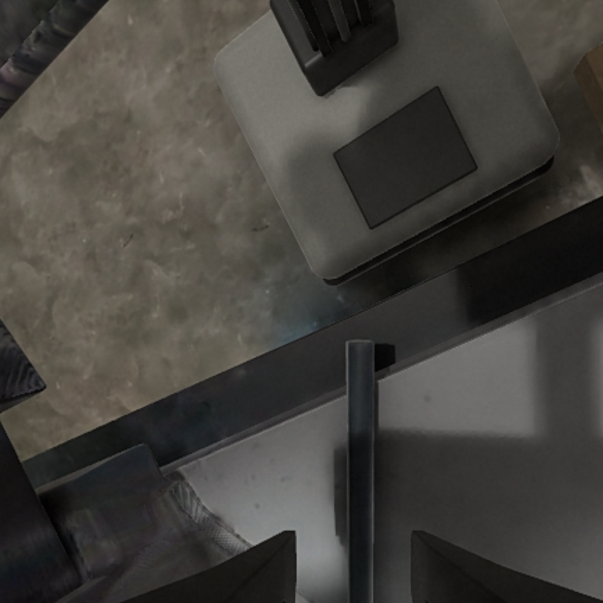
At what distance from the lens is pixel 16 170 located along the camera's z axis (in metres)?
1.19

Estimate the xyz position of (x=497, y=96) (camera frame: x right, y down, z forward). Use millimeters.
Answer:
(315, -316, 593)

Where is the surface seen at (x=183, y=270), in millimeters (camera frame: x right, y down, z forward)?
(-297, -67, 1028)

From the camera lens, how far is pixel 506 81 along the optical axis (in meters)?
0.59

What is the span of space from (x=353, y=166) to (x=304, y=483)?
2.079ft

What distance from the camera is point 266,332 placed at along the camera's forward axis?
3.134 feet

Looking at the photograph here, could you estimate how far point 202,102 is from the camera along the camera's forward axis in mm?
988

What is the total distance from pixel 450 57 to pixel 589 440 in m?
0.70

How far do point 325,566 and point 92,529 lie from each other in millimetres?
67

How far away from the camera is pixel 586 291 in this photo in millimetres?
83

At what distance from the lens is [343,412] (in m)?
0.10

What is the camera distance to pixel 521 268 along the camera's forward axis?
103mm

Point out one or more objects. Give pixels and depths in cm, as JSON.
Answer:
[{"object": "dark blue pencil", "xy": [362, 371], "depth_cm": 9.4}]

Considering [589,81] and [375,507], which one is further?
[589,81]

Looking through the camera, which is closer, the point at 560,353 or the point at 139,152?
the point at 560,353

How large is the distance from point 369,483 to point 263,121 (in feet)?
2.41

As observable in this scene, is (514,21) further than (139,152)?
No

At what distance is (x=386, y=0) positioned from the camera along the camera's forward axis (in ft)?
1.86
